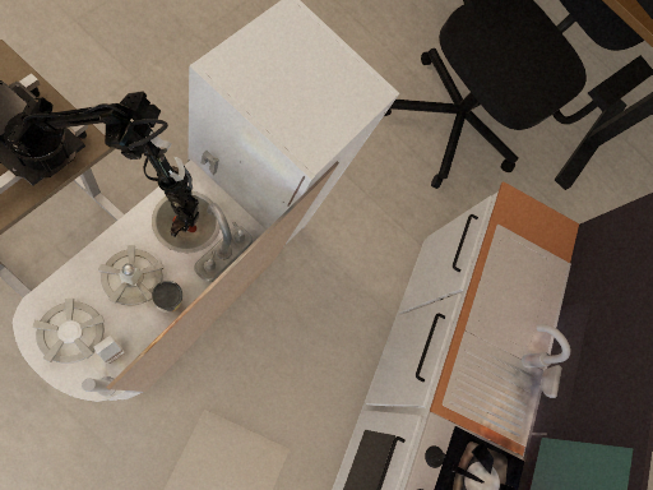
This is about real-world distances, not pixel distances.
Q1. Distance, the spot at <390, 357> to the spot at <500, 166>?
A1. The spot at <390, 357> and the spot at <500, 166> sit about 1.05 meters from each other.

Q2. Now find how far the spout located at <222, 222> is from the tin can located at <166, 299>.
A2. The direct distance between the tin can located at <166, 299> and the spout located at <222, 222> works out to 0.21 meters.

Q3. I want to know how far the spot at <469, 272> is from the spot at <644, 3>.
A3. The real-world distance between the spot at <469, 272> and the spot at <644, 3> is approximately 1.03 meters.

Q4. How far away does the spot at <390, 357> sit from the point where this was shot?
A4. Relative to the camera, the spot at <390, 357> sits at a depth of 1.62 meters.

Q5. What's the depth to the spot at <144, 222>?
A5. Along the camera's viewing axis, the spot at <144, 222> is 1.16 meters out.

